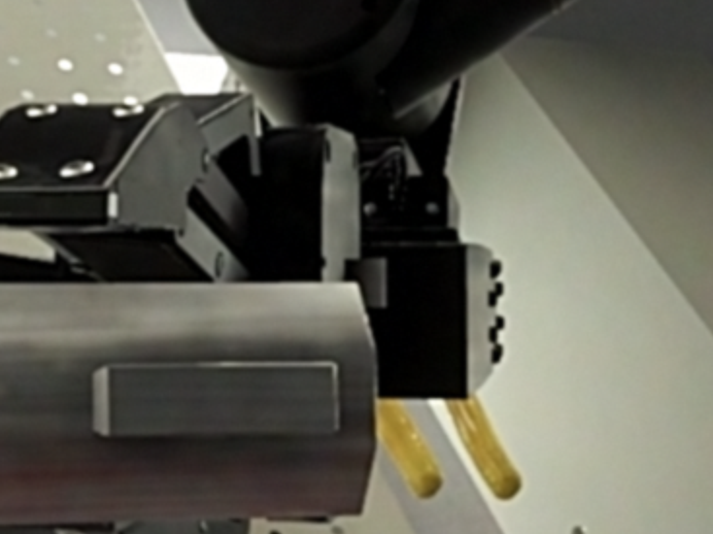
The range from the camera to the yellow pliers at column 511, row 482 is 548 millimetres.
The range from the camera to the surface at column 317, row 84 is 405 millimetres.
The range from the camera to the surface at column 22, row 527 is 211 millimetres.
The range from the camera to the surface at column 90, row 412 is 144 millimetres.
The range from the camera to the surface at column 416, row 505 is 708 millimetres.
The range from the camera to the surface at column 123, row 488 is 148 millimetres.
